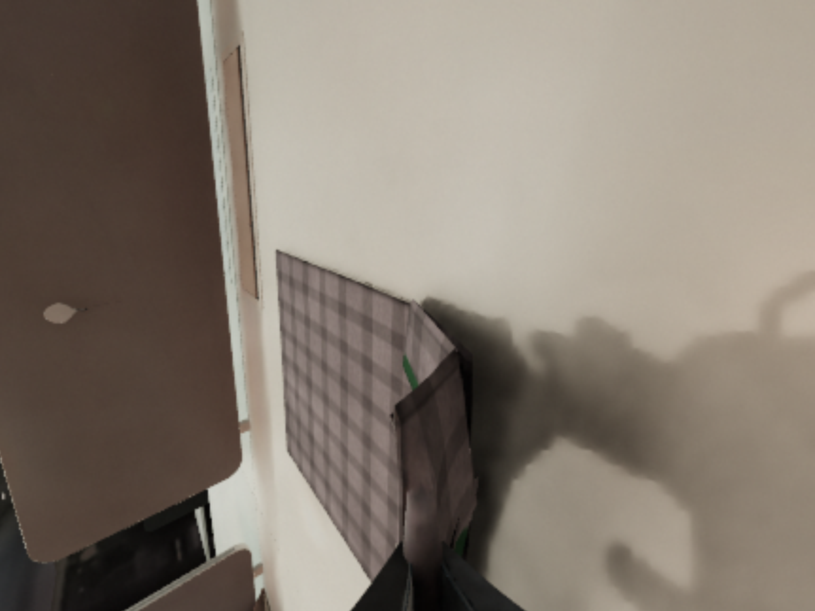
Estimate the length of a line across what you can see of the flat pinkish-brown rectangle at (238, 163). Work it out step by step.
Actual size ≈ 36.5 cm
Opposite edges: (230, 54), (248, 291)
Size in the image = sqrt((248 - 230)^2 + (291 - 54)^2) = 238 px
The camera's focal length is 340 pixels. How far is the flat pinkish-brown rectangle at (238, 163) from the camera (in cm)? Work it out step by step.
Depth = focal length * actual size / size in the image = 340 * 36.5 / 238 = 52.1 cm
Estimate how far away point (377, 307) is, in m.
0.28
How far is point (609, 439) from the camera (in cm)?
15.4
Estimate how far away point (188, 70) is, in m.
0.54
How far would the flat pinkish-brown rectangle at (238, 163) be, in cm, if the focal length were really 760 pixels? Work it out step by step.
Depth = focal length * actual size / size in the image = 760 * 36.5 / 238 = 116.6 cm
